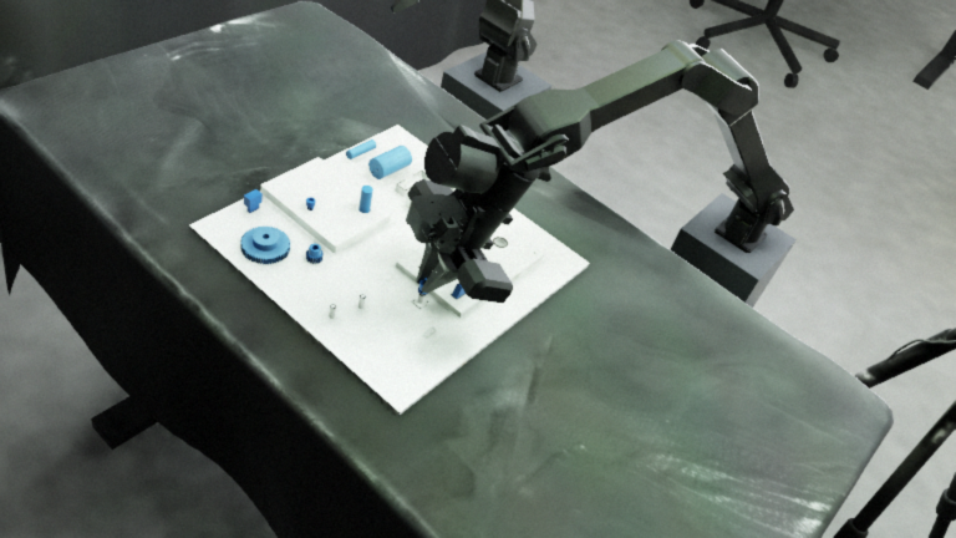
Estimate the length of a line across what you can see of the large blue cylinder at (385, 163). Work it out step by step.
Real size ~ 6.6 cm
Opposite edges: (369, 171), (410, 152)
Size in pixels = sqrt((410 - 369)**2 + (171 - 152)**2) = 45 px
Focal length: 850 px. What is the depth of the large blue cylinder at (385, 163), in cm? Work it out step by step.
Depth = focal length * real size / size in pixels = 850 * 6.6 / 45 = 124.7 cm
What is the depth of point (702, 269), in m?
1.317
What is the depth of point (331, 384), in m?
0.972
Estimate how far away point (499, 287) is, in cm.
96.5
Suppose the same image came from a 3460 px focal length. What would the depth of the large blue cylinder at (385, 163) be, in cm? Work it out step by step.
Depth = focal length * real size / size in pixels = 3460 * 6.6 / 45 = 507.5 cm
